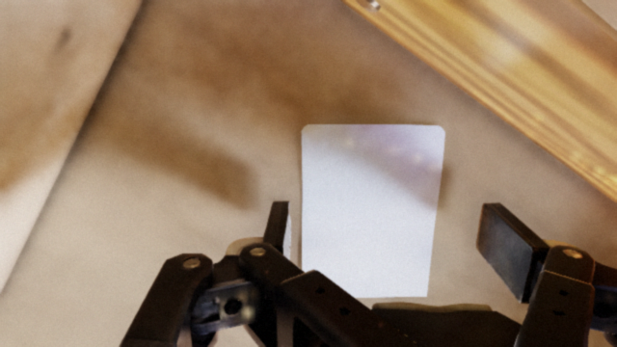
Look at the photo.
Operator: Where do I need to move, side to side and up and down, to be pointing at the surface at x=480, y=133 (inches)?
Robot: Move the gripper 1.6 inches right and 1.4 inches up.
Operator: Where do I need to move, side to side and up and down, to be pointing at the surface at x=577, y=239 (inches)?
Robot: Move the gripper 3.7 inches right and 0.7 inches down.
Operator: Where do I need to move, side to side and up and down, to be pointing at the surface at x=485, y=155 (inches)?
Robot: Move the gripper 1.7 inches right and 1.0 inches up.
